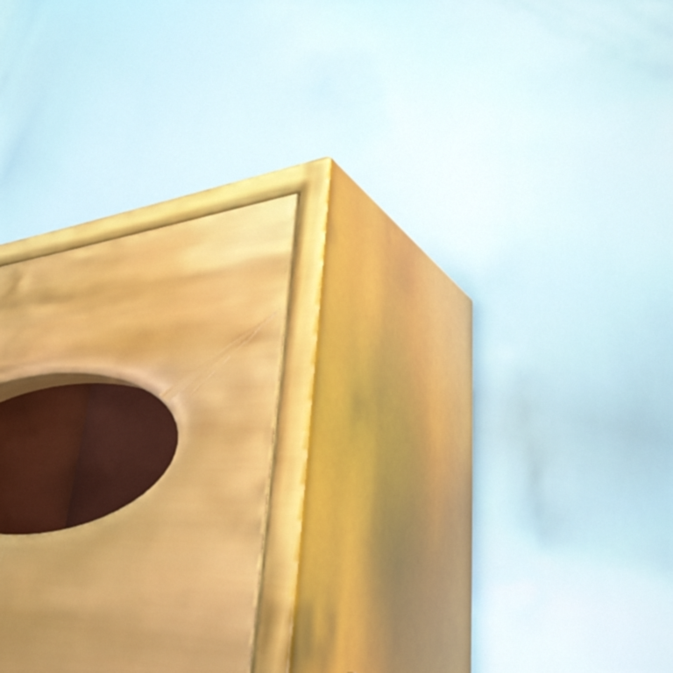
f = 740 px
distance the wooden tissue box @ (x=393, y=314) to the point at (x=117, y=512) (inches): 2.9
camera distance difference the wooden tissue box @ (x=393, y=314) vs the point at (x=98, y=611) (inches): 1.0
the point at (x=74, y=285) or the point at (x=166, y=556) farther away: point at (x=74, y=285)
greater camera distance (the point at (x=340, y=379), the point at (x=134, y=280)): point at (x=134, y=280)
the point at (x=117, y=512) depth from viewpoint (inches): 6.0
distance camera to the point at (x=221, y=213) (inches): 6.6
